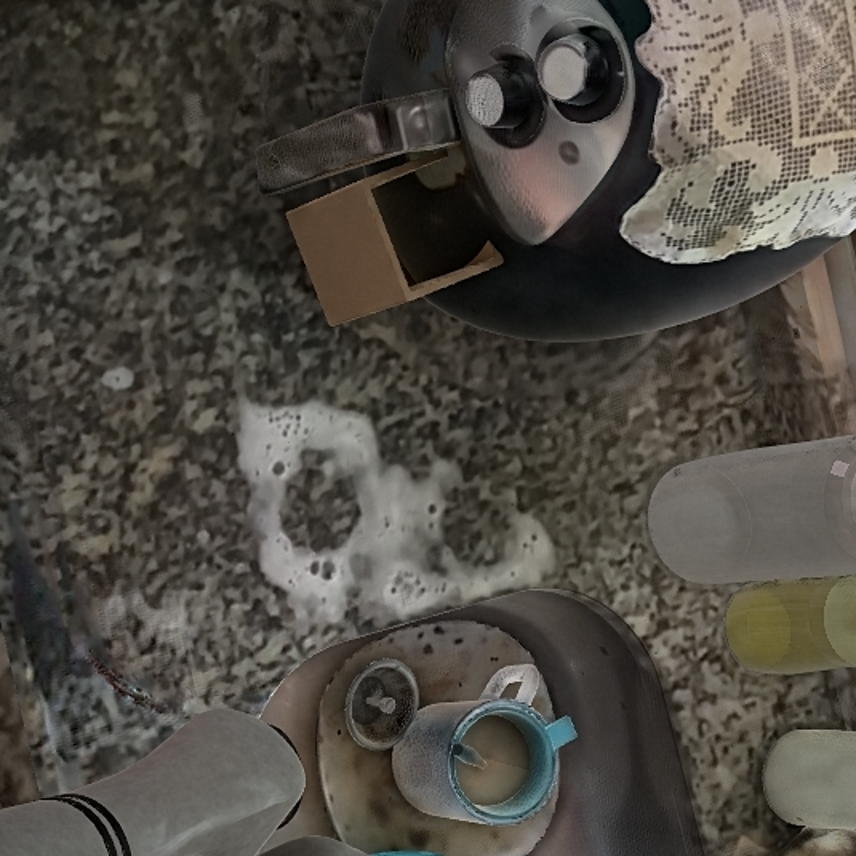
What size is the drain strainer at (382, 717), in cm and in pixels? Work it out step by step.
Actual size ≈ 6.3 cm
Opposite edges: (382, 659), (382, 750)
Size in pixels = 750 − 659 = 91 px
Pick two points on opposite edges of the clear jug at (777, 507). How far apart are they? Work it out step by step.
Actual size ≈ 8.6 cm
Opposite edges: (769, 446), (788, 578)
Size in pixels = √((788 − 769)² + (578 − 446)²) = 133 px
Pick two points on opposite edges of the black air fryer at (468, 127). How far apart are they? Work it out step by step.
Actual size ≈ 25.3 cm
Opposite edges: (380, 10), (625, 335)
Size in pixels = √((625 − 380)² + (335 − 10)²) = 407 px
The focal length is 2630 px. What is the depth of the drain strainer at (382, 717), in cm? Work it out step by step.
Distance from the camera = focal length × actual size / size in pixels = 2630 × 6.3 / 91 = 182.1 cm
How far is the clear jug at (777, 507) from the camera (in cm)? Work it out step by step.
Distance from the camera = focal length × actual size / size in pixels = 2630 × 8.6 / 133 = 170.1 cm
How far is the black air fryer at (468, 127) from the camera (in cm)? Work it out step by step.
Distance from the camera = focal length × actual size / size in pixels = 2630 × 25.3 / 407 = 163.5 cm
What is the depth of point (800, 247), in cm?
153.9
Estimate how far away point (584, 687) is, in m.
1.867
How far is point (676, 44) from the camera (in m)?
1.443
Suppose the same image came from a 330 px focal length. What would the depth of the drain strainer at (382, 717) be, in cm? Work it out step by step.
Distance from the camera = focal length × actual size / size in pixels = 330 × 6.3 / 91 = 22.8 cm
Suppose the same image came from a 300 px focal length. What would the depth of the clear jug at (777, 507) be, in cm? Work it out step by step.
Distance from the camera = focal length × actual size / size in pixels = 300 × 8.6 / 133 = 19.4 cm
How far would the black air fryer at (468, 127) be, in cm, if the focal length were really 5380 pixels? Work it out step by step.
Distance from the camera = focal length × actual size / size in pixels = 5380 × 25.3 / 407 = 334.4 cm
